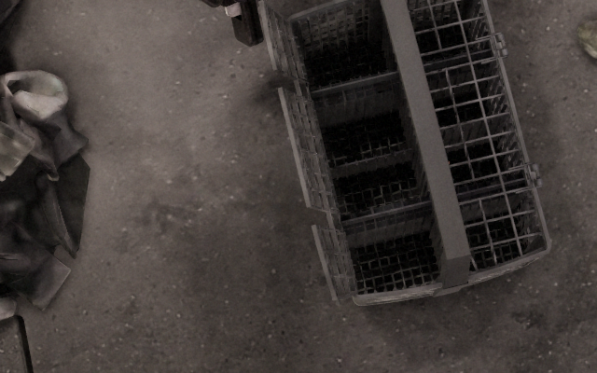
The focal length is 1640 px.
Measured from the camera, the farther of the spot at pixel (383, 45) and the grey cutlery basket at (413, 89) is the spot at pixel (383, 45).
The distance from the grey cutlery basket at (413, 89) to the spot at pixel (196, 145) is 0.28 m.
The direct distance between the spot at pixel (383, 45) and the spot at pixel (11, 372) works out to 0.39 m.
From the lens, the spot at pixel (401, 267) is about 1.30 m away.
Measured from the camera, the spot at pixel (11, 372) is 1.31 m away.
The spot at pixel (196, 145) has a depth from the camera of 1.33 m.
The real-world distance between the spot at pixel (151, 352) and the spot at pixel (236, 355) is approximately 0.07 m.
